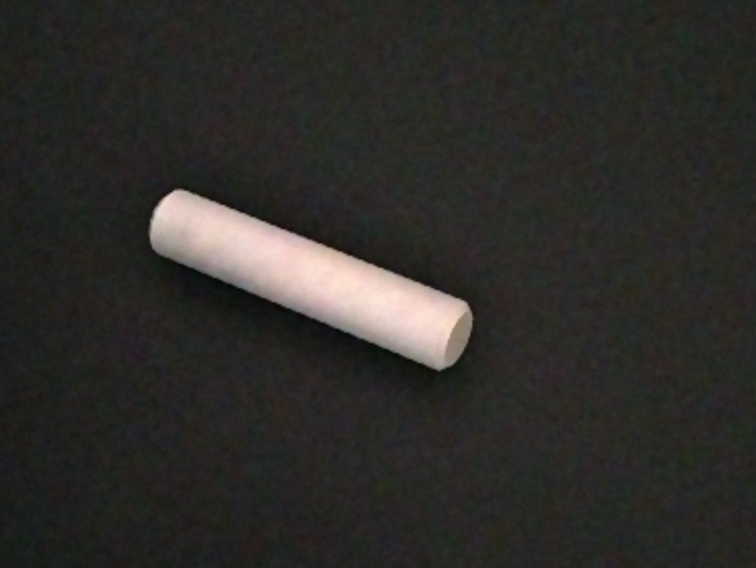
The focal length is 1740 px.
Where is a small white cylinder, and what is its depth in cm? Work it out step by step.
Location: (438, 327)
Endpoints: (154, 212), (467, 342)
Size in pixels = sqrt((467 - 154)**2 + (342 - 212)**2) = 339 px
True size ~ 4.9 cm
Distance from the camera = focal length * true size / size in pixels = 1740 * 4.9 / 339 = 25.2 cm
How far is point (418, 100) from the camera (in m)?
0.246
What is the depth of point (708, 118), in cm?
23.0
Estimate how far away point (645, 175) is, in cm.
23.3
